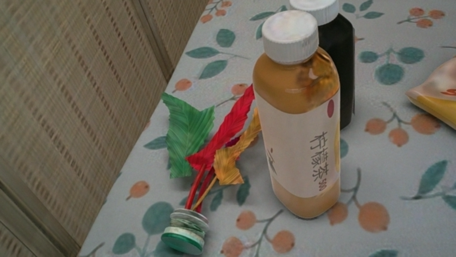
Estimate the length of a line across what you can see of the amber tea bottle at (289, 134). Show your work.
True size: about 6.2 cm
Edges: (263, 137), (339, 129)
Size in pixels = sqrt((339 - 263)^2 + (137 - 129)^2) = 76 px
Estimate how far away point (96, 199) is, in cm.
69.0
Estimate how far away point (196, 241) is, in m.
0.386
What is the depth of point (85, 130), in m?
0.671
